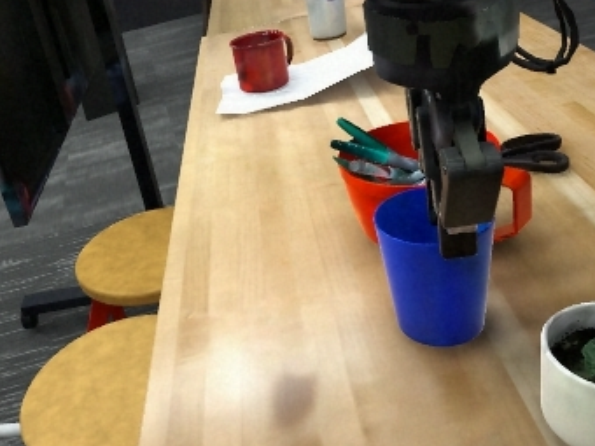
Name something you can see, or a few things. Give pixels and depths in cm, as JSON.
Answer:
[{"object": "dark red mug", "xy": [254, 55], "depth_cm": 102.3}]

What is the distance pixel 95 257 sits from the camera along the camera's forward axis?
52.59 inches

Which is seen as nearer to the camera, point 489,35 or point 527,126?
point 489,35

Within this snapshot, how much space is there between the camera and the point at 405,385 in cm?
48.5

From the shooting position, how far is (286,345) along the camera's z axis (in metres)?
0.535

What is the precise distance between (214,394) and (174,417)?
3.4 cm

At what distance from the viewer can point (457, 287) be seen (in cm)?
47.9

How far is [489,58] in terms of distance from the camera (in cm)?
34.7

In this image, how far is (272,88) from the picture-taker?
3.457ft

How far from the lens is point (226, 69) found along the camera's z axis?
121.9 centimetres

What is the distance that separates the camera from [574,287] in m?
0.554

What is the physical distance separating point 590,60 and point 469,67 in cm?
70.9

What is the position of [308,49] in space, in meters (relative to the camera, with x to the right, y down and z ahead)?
(0.020, -0.322, 1.239)

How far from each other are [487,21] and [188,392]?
32.9 cm

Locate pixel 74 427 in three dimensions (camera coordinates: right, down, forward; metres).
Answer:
(-0.317, 0.291, 0.936)

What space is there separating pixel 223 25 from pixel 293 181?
879 millimetres

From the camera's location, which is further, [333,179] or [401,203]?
[333,179]

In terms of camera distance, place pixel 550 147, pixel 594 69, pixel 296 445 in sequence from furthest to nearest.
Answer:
pixel 594 69
pixel 550 147
pixel 296 445
